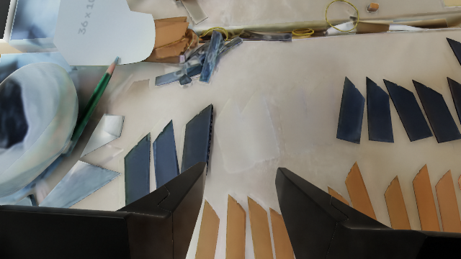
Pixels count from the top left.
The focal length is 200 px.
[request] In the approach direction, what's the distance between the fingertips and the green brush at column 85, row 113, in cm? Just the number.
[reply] 8.4
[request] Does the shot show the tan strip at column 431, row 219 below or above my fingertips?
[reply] Below
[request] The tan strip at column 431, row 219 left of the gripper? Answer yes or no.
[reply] No
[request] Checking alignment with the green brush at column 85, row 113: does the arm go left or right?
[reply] left
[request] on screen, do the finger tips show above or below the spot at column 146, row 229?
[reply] Above
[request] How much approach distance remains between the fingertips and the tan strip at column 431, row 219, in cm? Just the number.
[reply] 4.6
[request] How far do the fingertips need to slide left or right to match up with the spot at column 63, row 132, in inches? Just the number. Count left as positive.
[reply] 5.6
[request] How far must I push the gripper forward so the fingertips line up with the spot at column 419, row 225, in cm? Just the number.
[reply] 4.5
